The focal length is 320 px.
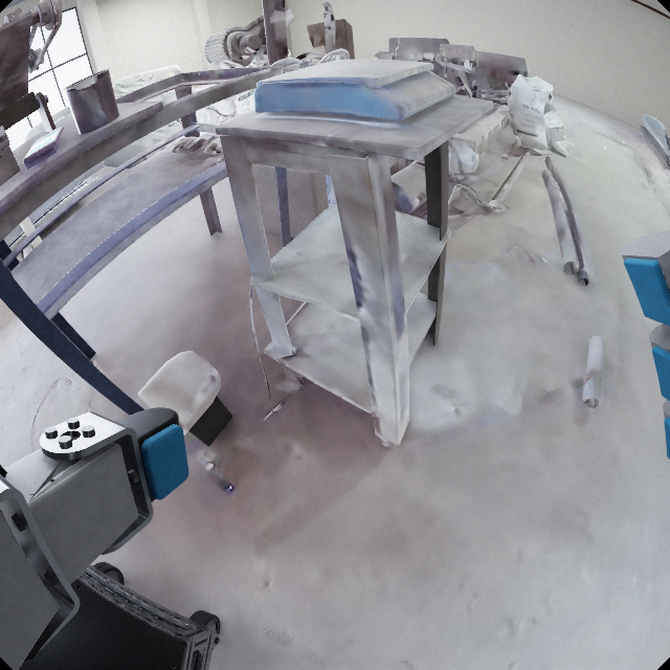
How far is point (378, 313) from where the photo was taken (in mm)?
492

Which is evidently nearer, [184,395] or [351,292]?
[351,292]

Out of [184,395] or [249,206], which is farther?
[184,395]

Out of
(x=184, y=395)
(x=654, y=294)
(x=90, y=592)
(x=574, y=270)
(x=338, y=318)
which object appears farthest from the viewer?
(x=574, y=270)

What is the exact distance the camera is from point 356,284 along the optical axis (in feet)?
1.530

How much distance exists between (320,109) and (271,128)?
0.233ft

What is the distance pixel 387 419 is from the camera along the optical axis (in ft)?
2.458

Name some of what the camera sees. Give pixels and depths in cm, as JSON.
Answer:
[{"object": "white block", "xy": [197, 398], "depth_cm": 73.6}, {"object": "grey metal scale stand", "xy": [344, 274], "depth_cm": 63.1}, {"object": "black smartphone", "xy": [50, 138], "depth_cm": 37.0}, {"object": "grey pipe", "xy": [561, 217], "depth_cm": 137.8}, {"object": "metal cylinder", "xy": [99, 112], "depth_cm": 40.1}]

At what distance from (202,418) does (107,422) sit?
2.735 ft

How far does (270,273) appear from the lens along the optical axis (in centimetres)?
63.6

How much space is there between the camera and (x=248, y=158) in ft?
1.413

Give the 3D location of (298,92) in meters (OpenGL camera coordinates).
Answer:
(-0.049, 0.331, -0.349)

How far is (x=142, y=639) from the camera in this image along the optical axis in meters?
0.297

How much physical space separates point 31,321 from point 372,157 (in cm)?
73.7

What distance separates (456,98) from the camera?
42.0cm

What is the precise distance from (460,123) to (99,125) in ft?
2.154

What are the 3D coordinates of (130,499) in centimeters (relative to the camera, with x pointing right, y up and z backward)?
(-6.0, -4.8, -7.1)

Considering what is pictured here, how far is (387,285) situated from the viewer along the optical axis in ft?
1.481
